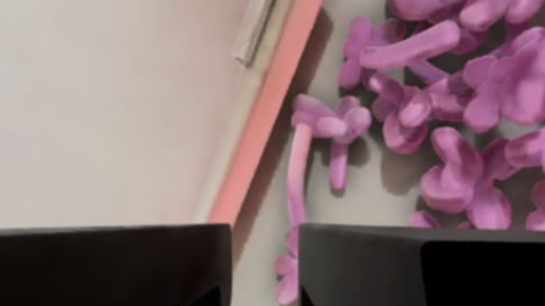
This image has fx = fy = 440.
How far into the scene is pixel x=249, y=142, counting from the camera? (in inches) Roughly is fine. 7 inches
For this image, determine the depth of pixel x=34, y=0. (in inches) Roughly is fine. 6 inches
Find out if pixel x=237, y=81 is farther than 10 inches from the camera
Yes or no? No
From where the camera is, is pixel x=517, y=245 the more distant one compared to pixel x=370, y=30? Yes or no? No
Camera-to-pixel x=181, y=160 range? (in inches) Roughly is fine. 8 inches
